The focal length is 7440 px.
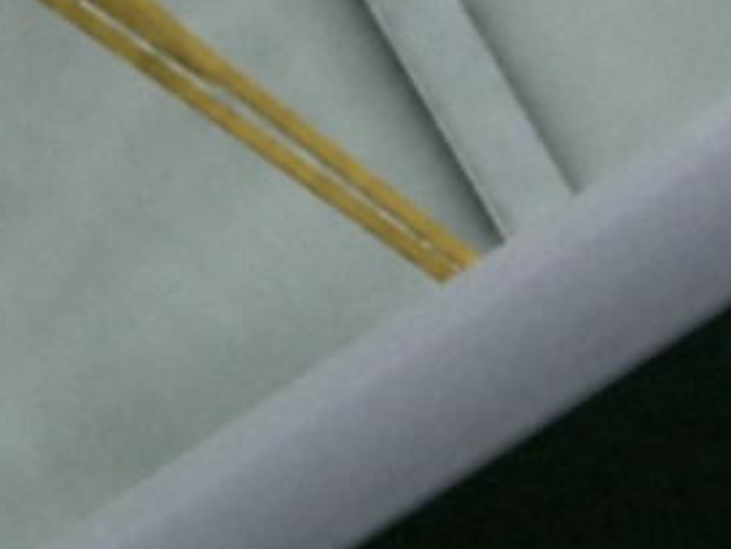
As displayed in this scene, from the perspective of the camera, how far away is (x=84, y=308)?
2588mm

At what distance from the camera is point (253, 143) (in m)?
2.316

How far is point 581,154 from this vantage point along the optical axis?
2.604 metres

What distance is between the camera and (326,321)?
2.592m

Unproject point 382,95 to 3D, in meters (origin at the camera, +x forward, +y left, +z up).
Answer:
(2.602, -0.006, 0.063)

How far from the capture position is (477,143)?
2.584 meters

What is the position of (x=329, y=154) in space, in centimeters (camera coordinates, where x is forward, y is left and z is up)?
(224.7, 1.1, 3.6)

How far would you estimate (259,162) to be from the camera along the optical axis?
259.7 centimetres

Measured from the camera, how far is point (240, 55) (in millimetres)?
2601

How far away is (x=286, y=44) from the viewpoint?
260.2 centimetres

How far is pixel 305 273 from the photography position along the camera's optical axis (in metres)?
2.594
